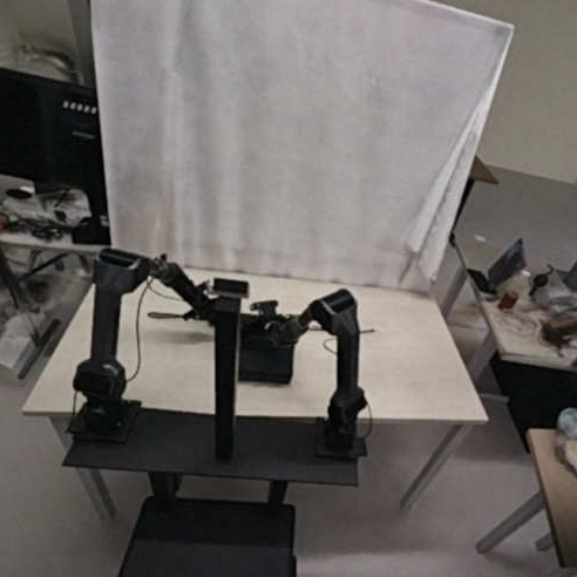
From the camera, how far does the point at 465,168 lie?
4.413ft

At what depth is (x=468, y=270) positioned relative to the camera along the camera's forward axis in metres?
1.93

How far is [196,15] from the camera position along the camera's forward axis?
1.18 meters

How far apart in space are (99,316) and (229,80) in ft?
2.64

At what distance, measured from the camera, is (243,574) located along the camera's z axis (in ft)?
3.14

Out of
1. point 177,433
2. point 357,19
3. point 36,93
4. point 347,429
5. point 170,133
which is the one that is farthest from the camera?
point 36,93

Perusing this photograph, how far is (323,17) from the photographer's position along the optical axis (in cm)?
116.1

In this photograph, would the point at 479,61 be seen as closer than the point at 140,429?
No

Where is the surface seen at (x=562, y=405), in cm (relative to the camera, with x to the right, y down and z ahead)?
(140.4, 59.7, 171.8)

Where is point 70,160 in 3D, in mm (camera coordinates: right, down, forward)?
(-786, -459, 1634)

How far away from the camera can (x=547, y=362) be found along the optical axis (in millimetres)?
1429

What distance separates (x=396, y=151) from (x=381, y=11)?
38.7 cm

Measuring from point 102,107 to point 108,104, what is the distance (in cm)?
2.0

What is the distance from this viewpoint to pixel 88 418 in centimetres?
95.5

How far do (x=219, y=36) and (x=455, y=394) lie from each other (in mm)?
1313

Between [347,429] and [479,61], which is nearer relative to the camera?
[347,429]

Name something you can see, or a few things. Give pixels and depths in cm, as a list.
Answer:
- white curtain (192,92): 128.5 cm

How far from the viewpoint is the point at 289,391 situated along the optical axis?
1.19 metres
